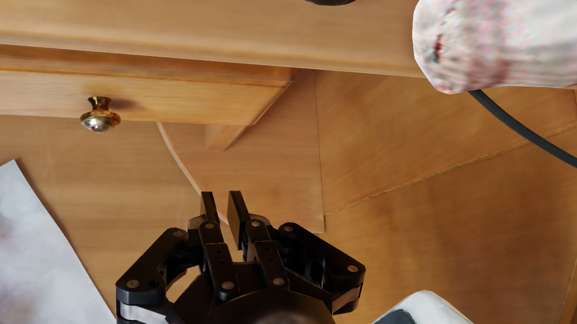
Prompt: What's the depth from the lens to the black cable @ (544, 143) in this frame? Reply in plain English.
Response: The depth of the black cable @ (544, 143) is 22.7 cm.

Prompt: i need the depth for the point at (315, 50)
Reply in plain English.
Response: From where the picture was taken, the point at (315, 50) is about 20.8 cm away.

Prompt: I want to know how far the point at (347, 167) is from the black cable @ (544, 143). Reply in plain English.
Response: The point at (347, 167) and the black cable @ (544, 143) sit about 30.3 cm from each other.

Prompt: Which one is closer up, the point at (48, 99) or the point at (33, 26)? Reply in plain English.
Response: Looking at the point at (48, 99) and the point at (33, 26), the camera sits closer to the point at (33, 26).

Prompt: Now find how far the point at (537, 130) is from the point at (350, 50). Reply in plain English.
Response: The actual distance between the point at (350, 50) and the point at (537, 130) is close to 14.6 cm.

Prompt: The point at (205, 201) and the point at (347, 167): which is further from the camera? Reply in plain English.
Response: Out of the point at (205, 201) and the point at (347, 167), the one further from the camera is the point at (347, 167).

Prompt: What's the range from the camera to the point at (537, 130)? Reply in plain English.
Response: The depth of the point at (537, 130) is 30.9 cm.

